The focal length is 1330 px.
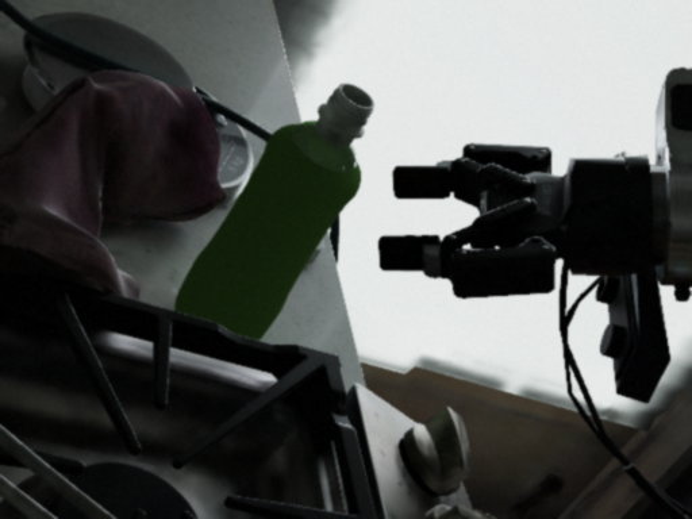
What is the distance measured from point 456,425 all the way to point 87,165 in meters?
0.302

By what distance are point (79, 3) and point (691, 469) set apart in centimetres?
149.1

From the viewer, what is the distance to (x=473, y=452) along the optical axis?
7.024 feet

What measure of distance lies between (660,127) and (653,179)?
0.050m

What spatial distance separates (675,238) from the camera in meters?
0.781

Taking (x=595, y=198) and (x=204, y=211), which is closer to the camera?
(x=595, y=198)

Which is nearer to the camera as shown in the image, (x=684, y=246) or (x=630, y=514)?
(x=684, y=246)

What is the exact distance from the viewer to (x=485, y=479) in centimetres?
219.2

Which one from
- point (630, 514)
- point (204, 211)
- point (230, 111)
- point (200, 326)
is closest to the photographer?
point (200, 326)

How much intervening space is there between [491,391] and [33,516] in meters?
1.569

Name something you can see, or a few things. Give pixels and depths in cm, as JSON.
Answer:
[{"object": "pink cloth", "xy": [139, 165], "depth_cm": 93.6}, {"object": "range knob", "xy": [438, 468], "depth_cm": 87.2}, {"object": "green bottle", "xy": [256, 262], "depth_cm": 85.1}]

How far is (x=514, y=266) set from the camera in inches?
30.25

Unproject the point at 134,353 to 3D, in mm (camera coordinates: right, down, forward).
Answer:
(-134, 60, 846)

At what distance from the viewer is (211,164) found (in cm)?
97.5

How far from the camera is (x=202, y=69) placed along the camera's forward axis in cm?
117.6

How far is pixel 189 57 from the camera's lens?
3.877 ft

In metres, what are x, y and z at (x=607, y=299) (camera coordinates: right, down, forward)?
(0.173, 0.026, 0.883)

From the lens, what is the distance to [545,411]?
2.103 meters
